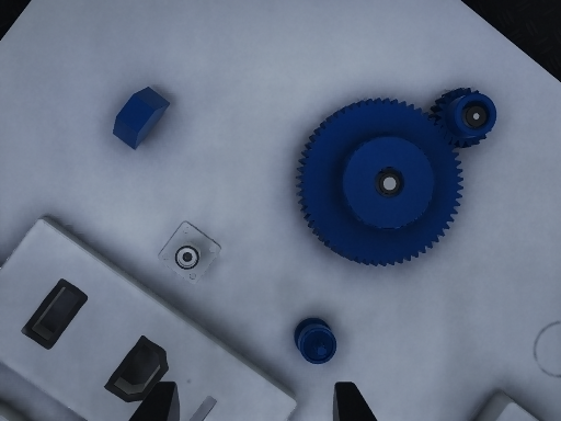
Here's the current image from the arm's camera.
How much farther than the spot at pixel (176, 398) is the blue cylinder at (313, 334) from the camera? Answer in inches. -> 3.8
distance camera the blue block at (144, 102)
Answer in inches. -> 8.2
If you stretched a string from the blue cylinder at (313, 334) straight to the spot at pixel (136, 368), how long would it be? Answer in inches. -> 2.7
